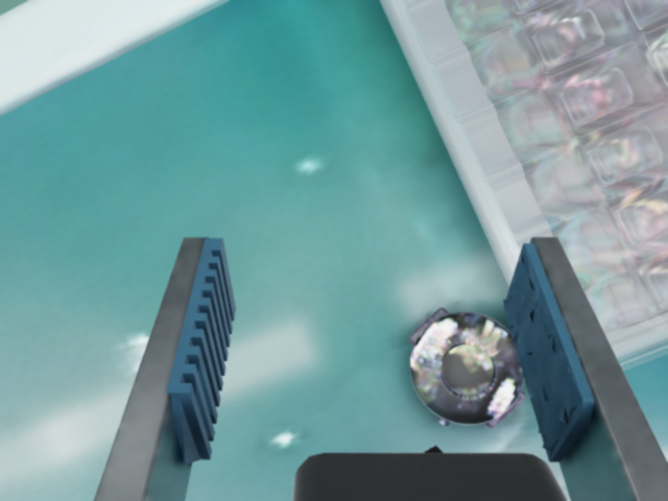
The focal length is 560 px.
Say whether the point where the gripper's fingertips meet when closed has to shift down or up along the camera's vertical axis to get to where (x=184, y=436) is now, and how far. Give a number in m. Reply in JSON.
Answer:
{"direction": "down", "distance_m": 0.027}

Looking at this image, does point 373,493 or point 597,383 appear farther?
point 597,383

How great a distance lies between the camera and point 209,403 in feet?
0.37

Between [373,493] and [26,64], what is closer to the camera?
[373,493]

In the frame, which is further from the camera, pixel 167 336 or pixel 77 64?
pixel 77 64

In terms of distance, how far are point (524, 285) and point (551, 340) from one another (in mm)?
19

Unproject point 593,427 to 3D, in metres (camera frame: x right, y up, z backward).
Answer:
(0.045, -0.030, -0.096)

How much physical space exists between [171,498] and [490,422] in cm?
15.6

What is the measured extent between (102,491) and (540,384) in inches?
3.28

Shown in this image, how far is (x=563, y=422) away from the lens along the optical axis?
0.10m

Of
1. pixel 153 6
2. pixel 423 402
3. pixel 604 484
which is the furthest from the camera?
pixel 153 6

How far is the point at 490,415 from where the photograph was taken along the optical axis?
0.716ft

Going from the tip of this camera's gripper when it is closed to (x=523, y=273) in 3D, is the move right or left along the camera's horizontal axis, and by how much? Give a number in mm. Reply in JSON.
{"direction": "right", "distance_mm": 34}

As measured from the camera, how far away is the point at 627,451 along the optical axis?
0.09 metres

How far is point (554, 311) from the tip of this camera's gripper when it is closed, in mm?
42

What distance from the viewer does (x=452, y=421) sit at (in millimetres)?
222

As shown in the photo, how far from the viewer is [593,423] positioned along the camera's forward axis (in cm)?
9.6

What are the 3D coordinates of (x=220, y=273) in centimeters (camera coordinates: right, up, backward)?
(-2.5, -0.5, -12.3)

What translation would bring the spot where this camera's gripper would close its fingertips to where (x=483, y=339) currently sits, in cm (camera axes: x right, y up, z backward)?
(5.0, -2.9, -8.5)

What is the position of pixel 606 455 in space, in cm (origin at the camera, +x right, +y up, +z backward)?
(4.5, -3.4, -9.1)

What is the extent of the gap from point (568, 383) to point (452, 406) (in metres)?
0.12

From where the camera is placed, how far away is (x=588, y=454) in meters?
0.10

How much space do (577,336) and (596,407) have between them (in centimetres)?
1.4

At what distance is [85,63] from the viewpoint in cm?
26.0

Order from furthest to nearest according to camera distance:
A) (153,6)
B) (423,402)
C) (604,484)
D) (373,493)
(153,6) > (423,402) > (604,484) > (373,493)

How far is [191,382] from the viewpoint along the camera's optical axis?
3.96 inches

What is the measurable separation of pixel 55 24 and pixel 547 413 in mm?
269
